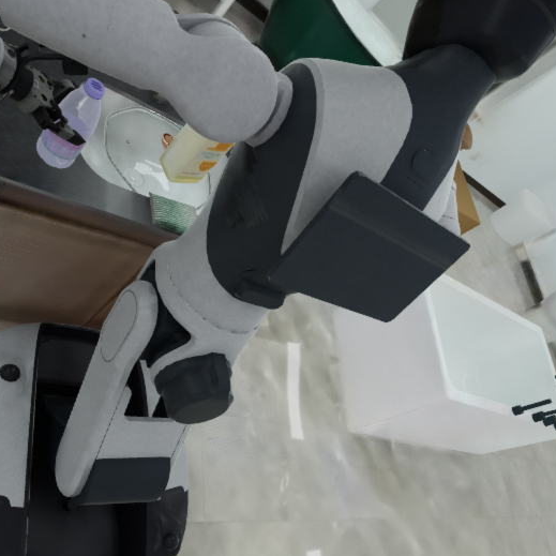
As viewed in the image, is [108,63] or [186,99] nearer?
[108,63]

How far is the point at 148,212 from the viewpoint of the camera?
44.95 inches

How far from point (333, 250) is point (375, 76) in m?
0.217

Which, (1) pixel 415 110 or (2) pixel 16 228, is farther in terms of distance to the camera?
(2) pixel 16 228

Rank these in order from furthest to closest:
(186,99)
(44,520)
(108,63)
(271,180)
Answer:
(44,520) → (271,180) → (186,99) → (108,63)

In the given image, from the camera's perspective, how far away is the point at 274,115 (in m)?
0.638

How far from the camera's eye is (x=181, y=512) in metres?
1.286

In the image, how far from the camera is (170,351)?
883mm

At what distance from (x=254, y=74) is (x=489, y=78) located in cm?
30.1

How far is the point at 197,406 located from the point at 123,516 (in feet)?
2.033

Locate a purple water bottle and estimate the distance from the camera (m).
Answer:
[87, 106], 0.882 m

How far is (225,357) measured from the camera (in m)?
0.906

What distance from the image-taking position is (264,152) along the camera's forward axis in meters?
0.669

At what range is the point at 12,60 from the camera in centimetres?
78.0

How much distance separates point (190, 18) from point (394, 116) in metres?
0.266

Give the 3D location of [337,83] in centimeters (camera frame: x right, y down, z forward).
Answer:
(7.2, -23.4, 62.9)

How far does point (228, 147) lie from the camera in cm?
113.2

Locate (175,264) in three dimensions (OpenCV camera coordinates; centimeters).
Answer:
(-17.8, -2.3, 86.1)
